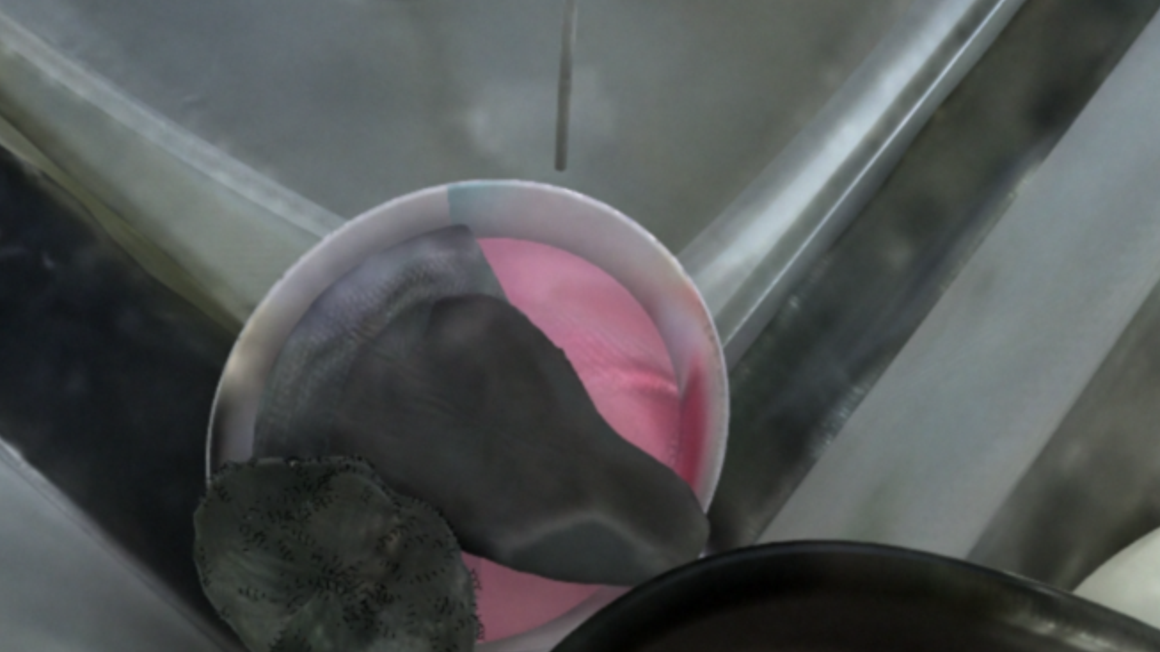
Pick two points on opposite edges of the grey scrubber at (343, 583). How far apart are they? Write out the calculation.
True size ≈ 5.7 cm
Opposite edges: (202, 589), (477, 579)
Size in the image = √((477 - 202)² + (589 - 579)²) = 275 px
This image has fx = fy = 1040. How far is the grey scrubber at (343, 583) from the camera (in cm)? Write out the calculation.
Depth = focal length · true size / size in the image = 1040 · 5.7 / 275 = 21.6 cm
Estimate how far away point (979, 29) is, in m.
0.356
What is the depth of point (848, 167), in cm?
34.2
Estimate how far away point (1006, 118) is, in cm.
34.9
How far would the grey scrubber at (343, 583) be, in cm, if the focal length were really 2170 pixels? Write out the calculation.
Depth = focal length · true size / size in the image = 2170 · 5.7 / 275 = 45.0 cm
